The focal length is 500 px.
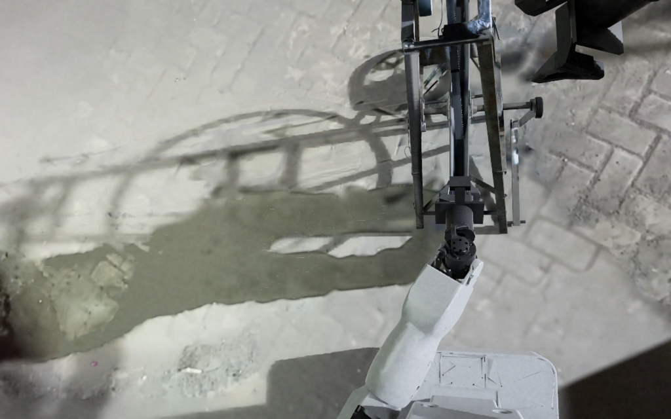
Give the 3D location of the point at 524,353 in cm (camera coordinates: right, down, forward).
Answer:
(54.1, 41.3, 143.8)

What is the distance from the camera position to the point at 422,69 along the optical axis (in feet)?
4.686

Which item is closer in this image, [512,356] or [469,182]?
[469,182]

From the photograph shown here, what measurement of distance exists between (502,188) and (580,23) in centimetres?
90.0

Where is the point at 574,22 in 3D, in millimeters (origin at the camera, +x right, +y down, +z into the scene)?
(253, -199, 533)

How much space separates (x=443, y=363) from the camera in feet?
4.736

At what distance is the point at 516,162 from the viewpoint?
1.668 m

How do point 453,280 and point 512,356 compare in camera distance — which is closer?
point 453,280

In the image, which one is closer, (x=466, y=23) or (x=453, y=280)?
(x=466, y=23)

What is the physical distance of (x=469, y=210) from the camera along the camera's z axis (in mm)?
1064

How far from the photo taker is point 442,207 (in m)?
1.082

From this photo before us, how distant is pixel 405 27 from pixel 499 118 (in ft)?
1.631

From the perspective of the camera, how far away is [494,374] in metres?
1.405

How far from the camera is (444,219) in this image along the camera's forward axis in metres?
1.107

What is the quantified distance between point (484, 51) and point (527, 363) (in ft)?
2.962

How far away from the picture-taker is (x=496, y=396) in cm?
139.5

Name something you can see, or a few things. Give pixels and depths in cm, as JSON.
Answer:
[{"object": "pedal-powered wheeled machine", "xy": [477, 41], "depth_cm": 87.7}]

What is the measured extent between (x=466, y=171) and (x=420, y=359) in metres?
0.414
